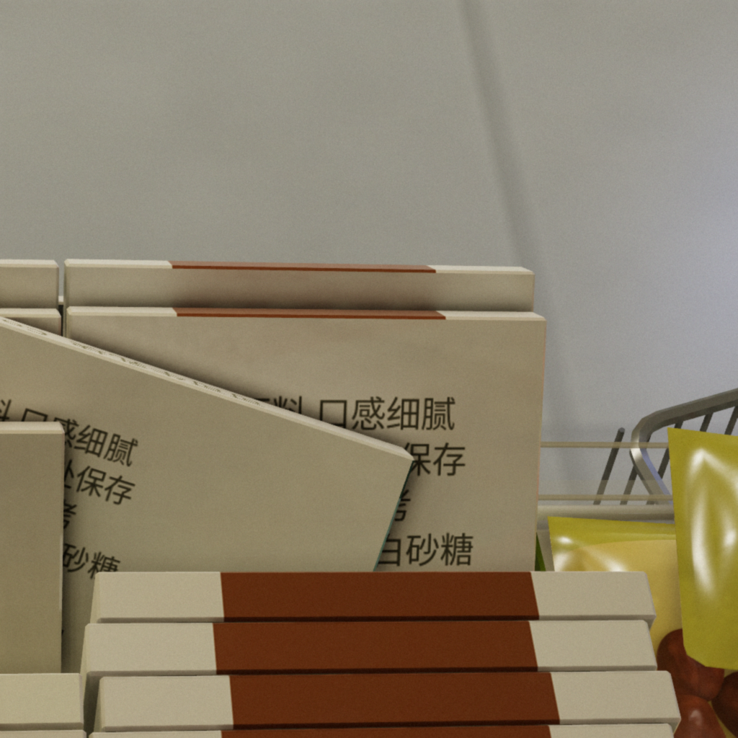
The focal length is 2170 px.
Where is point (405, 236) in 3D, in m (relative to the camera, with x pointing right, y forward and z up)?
(0.041, 2.415, 0.148)

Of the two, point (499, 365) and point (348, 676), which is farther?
point (499, 365)

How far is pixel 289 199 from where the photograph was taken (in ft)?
7.950

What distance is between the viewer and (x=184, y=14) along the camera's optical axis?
8.531ft

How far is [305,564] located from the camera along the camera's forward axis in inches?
17.43

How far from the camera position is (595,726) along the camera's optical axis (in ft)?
1.219

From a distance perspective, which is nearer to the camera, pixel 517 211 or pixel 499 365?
pixel 499 365

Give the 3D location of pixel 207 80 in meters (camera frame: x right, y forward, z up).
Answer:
(-0.189, 2.531, 0.337)

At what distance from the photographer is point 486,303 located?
465 millimetres

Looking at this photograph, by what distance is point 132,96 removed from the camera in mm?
2493

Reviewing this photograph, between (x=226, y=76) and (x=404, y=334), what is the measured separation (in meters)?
2.124

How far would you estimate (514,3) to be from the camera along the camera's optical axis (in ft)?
8.905

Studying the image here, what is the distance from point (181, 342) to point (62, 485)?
0.137 ft

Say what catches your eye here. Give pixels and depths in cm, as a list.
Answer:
- shopping trolley (718, 404): 122.4 cm
- wafer box (303, 655): 37.1 cm

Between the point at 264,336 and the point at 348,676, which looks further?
the point at 264,336

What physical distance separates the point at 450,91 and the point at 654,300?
14.98 inches

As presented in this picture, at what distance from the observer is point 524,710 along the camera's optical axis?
0.371 meters

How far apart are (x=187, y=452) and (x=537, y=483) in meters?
0.078
